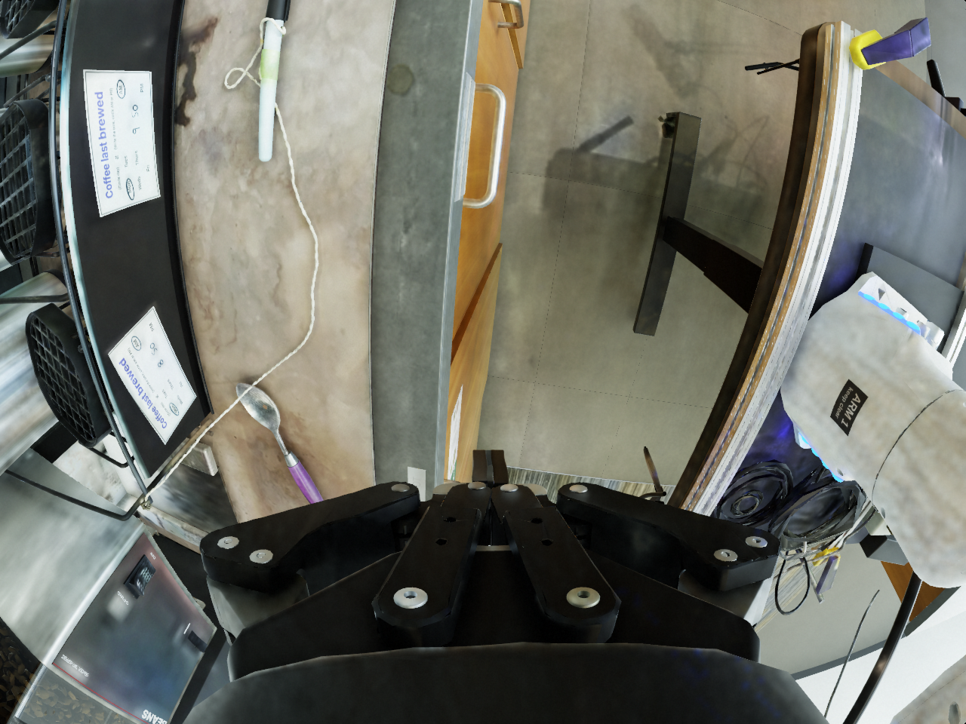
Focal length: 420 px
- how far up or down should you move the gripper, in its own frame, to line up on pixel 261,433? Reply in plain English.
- The TCP, moving up or down in the tool frame to center on pixel 261,433, needs to go 0.036 meters down.
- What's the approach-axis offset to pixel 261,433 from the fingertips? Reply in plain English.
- Projected onto the approach axis, the distance from the fingertips to pixel 261,433 comes to 0.168 meters.
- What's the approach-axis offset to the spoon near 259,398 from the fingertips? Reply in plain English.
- Projected onto the approach axis, the distance from the fingertips to the spoon near 259,398 comes to 0.150 meters.
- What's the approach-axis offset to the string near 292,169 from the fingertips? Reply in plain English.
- Projected onto the approach axis, the distance from the fingertips to the string near 292,169 comes to 0.076 meters.
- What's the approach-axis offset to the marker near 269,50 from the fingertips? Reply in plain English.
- Projected onto the approach axis, the distance from the fingertips to the marker near 269,50 comes to 0.038 meters.
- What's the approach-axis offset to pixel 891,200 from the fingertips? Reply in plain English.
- Projected onto the approach axis, the distance from the fingertips to pixel 891,200 comes to 0.085 meters.
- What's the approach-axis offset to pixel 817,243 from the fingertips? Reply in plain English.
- Projected onto the approach axis, the distance from the fingertips to pixel 817,243 comes to 0.094 meters.
